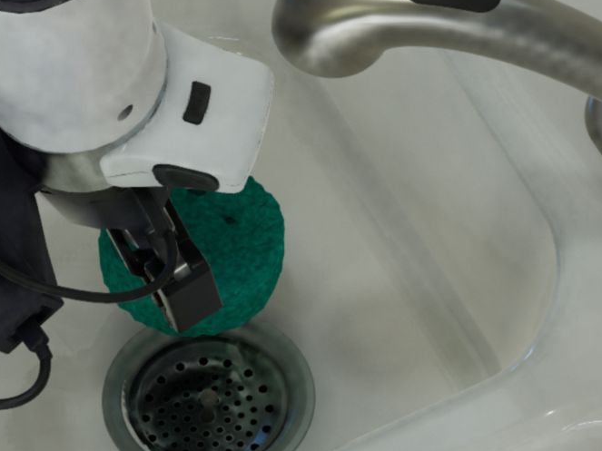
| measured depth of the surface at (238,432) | 1.92m |
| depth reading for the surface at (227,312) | 1.85m |
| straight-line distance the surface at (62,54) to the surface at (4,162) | 0.15m |
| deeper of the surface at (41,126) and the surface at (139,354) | the surface at (139,354) |
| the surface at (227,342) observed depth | 1.93m |
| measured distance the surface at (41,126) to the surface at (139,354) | 0.32m |
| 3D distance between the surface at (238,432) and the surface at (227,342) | 0.05m |
